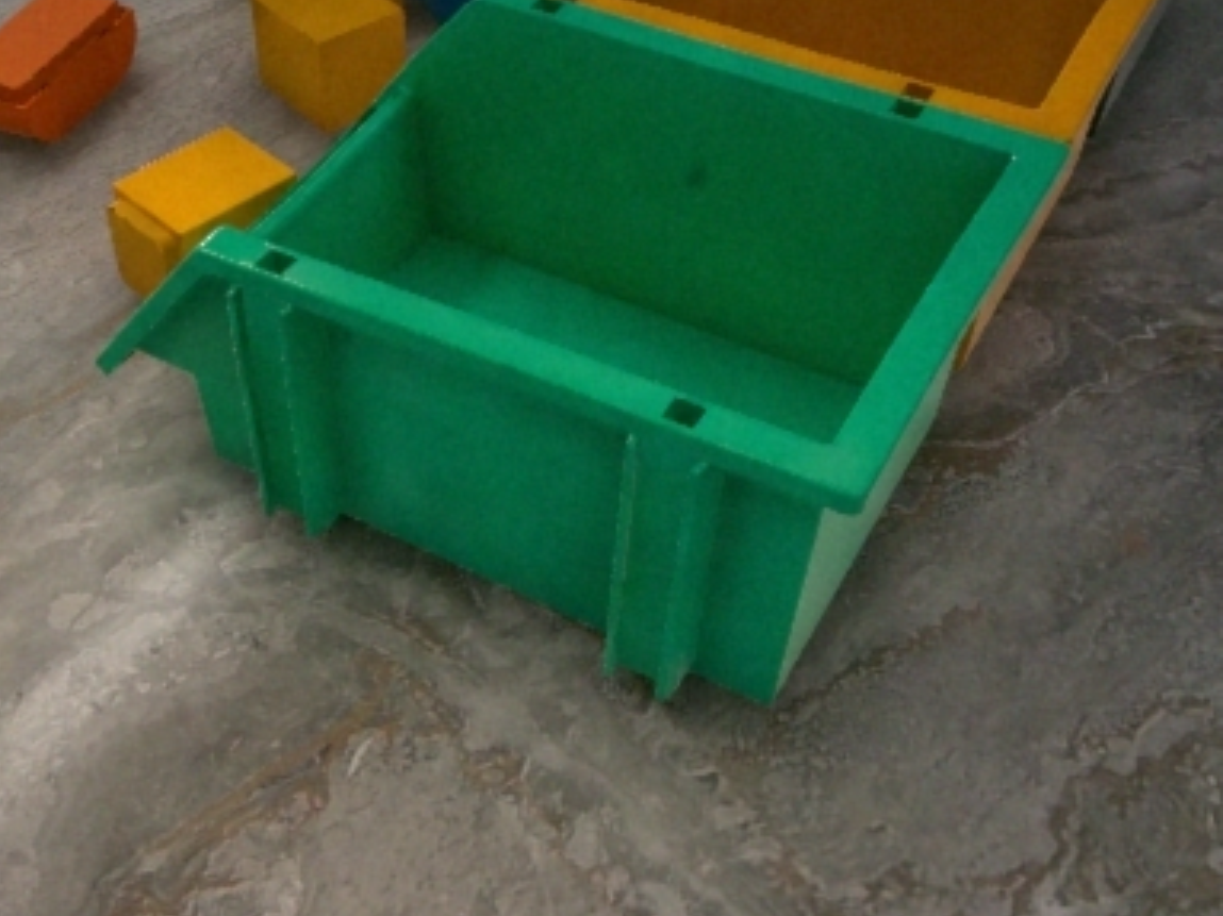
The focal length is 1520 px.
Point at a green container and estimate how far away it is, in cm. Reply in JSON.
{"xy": [550, 276], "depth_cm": 41.6}
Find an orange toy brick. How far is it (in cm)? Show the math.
Position in the image: (87, 33)
Opposite edges: (3, 22), (92, 111)
Size in pixels = √((92 - 3)² + (111 - 22)²) = 126 px
Real size ≈ 3.8 cm
Distance = focal length · real size / size in pixels = 1520 · 3.8 / 126 = 45.8 cm
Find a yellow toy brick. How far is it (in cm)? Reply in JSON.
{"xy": [346, 49], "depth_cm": 45.9}
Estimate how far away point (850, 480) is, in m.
0.26
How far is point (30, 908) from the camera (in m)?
0.29
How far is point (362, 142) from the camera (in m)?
0.39
